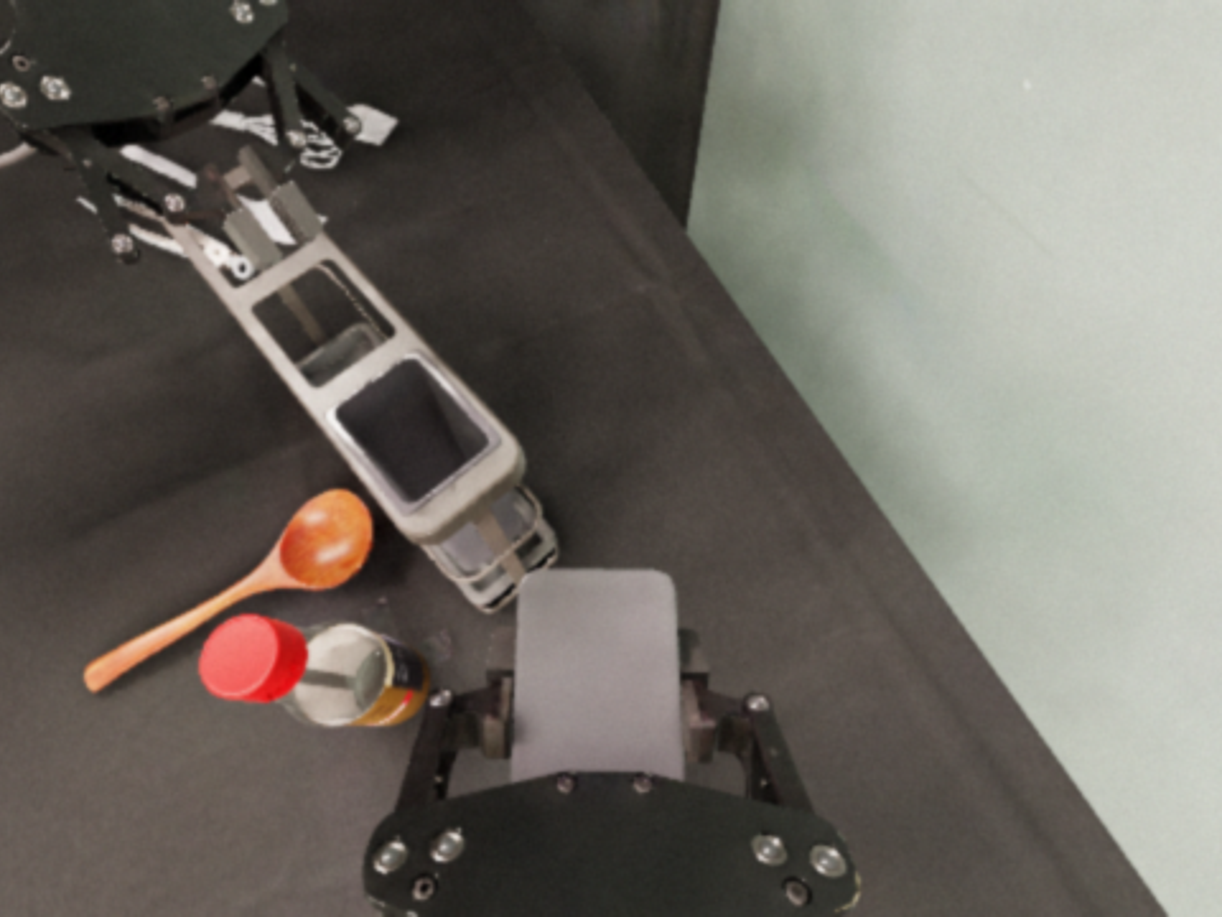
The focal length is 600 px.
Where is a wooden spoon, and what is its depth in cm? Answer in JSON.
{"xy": [316, 543], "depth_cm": 40.0}
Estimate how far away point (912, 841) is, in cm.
31.8
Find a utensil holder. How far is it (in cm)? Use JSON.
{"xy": [502, 467], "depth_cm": 24.4}
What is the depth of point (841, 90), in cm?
64.9
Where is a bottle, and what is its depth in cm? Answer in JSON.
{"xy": [291, 661], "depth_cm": 21.8}
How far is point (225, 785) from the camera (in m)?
0.35
